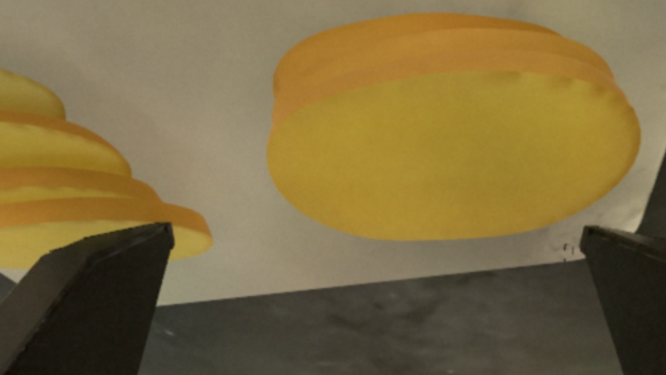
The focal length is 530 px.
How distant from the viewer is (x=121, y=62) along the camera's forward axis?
0.111 meters

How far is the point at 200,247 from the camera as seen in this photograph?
14.9 centimetres

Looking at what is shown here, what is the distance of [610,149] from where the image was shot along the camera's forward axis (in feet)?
0.331

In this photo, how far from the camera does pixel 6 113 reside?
0.359 feet

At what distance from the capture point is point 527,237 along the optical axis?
0.163 meters

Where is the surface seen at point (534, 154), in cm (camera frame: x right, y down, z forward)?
(3.9, -0.6, 10.2)

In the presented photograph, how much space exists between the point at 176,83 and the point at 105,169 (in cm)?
2.9

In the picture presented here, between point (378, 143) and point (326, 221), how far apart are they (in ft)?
0.093

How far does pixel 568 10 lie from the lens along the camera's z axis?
0.327ft

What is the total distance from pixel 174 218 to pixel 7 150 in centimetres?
3.8

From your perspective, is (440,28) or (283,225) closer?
(440,28)

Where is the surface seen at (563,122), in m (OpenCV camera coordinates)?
(0.041, -0.012, 0.095)

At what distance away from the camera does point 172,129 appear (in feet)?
0.416

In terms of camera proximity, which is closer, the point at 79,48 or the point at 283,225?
the point at 79,48

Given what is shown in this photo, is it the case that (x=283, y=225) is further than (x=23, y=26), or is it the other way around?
(x=283, y=225)

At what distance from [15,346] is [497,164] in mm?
85

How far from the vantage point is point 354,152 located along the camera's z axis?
102 millimetres
